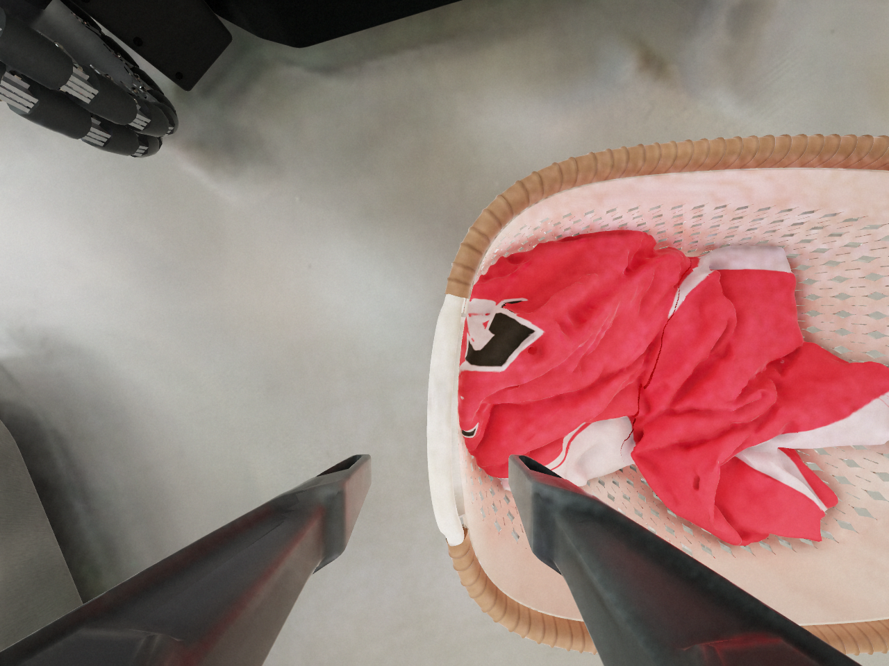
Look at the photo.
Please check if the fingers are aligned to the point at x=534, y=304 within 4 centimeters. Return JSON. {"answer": false}
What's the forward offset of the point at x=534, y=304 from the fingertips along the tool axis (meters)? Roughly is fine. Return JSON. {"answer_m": 0.12}
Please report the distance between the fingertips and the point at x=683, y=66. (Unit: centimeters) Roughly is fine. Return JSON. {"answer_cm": 38}
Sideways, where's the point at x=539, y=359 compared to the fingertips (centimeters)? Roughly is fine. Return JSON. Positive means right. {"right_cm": 6}
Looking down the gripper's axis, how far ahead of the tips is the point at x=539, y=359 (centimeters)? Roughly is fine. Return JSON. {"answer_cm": 9}
